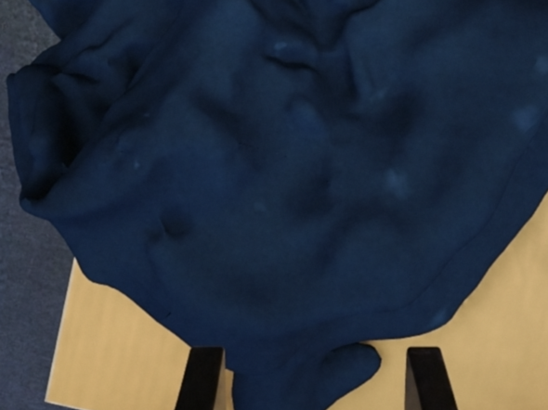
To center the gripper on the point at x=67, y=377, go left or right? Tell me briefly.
My answer: left.

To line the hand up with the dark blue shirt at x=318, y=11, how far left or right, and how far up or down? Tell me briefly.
Correction is 0.2 cm right and 5.9 cm up.

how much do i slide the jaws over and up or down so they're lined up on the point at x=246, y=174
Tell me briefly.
The offset is 2.1 cm left and 1.4 cm up.

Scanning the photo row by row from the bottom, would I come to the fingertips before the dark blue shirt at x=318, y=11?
Yes.

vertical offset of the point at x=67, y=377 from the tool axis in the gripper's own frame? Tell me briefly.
Go 11.9 cm down.

